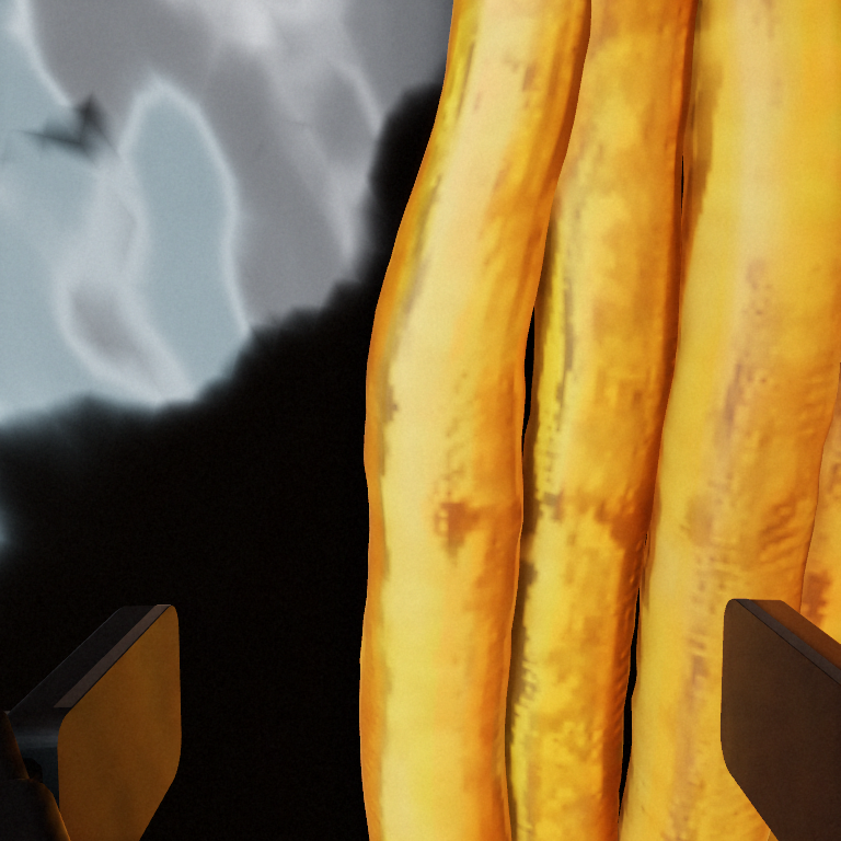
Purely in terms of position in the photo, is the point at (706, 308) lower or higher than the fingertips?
Higher
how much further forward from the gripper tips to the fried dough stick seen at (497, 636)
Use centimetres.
8.0 cm
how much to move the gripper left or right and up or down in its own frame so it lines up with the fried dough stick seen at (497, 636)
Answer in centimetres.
1.4 cm right, then 2.4 cm down
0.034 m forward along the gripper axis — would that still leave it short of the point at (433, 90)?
Yes
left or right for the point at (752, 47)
Right
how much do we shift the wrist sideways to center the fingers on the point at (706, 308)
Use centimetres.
5.3 cm right
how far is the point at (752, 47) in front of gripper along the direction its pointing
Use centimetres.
5.0 cm
